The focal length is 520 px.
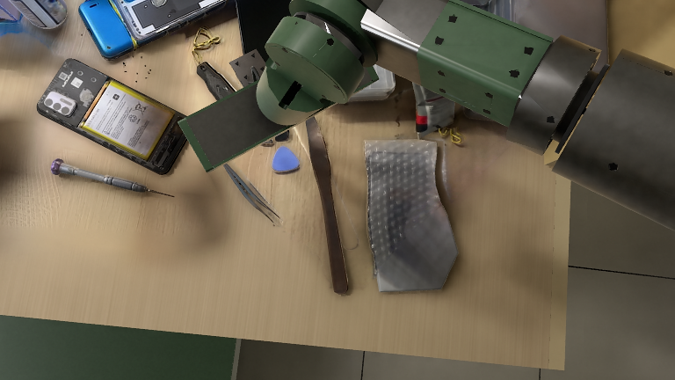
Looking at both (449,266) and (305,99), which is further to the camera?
(449,266)

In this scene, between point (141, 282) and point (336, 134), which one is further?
point (336, 134)

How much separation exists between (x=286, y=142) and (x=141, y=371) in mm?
685

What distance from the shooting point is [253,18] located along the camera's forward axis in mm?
629

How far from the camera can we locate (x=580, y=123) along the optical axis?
0.209 meters

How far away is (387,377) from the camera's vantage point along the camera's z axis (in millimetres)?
1345

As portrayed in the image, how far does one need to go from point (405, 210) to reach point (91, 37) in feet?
1.369

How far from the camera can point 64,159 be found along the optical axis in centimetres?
59.3

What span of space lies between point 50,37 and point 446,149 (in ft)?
1.602

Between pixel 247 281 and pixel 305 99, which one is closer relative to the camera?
pixel 305 99

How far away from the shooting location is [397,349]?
602 millimetres

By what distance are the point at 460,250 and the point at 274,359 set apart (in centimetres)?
83.6

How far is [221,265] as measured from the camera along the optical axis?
59.4 centimetres

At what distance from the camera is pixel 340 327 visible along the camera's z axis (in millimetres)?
598

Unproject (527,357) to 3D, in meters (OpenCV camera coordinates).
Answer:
(0.224, 0.197, 0.617)

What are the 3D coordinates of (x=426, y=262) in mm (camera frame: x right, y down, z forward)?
(104, 84, 610)

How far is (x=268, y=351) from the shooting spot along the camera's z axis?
132.3 cm
